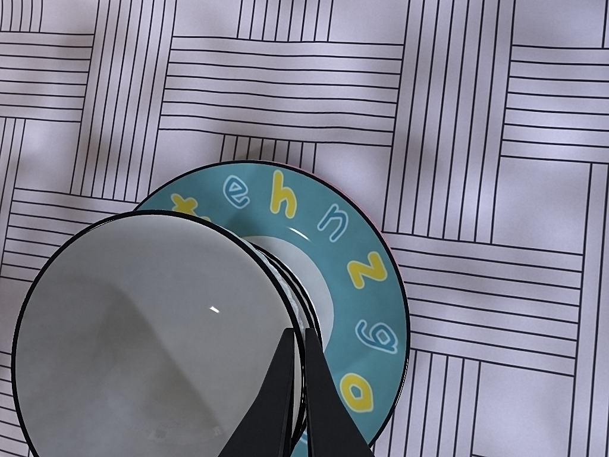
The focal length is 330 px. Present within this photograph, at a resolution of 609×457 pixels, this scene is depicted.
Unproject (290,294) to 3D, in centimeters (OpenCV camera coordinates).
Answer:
(-0.5, 2.5, 12.7)

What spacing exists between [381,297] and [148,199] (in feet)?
0.510

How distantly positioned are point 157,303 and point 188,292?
17 mm

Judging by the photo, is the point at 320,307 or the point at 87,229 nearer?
the point at 87,229

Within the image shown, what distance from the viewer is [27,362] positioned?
135mm

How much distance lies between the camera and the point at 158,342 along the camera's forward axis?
17.0 centimetres

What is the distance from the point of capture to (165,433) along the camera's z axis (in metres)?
0.155

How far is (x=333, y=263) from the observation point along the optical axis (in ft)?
0.698

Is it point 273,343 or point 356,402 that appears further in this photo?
point 356,402

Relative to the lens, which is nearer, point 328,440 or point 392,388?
point 328,440

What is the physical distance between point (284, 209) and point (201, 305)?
0.080 meters

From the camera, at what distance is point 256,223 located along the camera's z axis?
0.736ft

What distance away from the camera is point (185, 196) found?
0.217m

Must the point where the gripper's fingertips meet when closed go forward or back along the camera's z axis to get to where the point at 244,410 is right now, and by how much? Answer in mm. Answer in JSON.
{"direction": "forward", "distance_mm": 31}

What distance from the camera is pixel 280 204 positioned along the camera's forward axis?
8.50 inches

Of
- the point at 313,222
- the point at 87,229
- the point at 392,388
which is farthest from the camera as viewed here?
the point at 313,222

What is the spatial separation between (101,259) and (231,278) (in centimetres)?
5.6

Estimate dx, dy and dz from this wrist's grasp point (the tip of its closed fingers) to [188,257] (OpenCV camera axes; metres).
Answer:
(-0.054, -0.026, 0.038)

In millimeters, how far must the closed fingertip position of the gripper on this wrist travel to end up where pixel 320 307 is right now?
93

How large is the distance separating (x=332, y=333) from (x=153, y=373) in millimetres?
103

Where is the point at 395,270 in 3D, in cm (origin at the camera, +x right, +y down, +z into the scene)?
(5.0, 2.3, 18.4)

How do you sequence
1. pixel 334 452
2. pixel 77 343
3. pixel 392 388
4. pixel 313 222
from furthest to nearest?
pixel 313 222 → pixel 392 388 → pixel 77 343 → pixel 334 452

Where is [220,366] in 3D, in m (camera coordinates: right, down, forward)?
(-0.042, 0.069, 0.166)

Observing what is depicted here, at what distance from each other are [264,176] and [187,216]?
0.302 ft

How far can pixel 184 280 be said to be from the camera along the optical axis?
0.167 metres

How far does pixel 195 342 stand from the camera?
0.170m

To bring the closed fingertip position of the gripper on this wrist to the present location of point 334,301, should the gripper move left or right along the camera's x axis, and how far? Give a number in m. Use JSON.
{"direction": "right", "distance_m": 0.021}
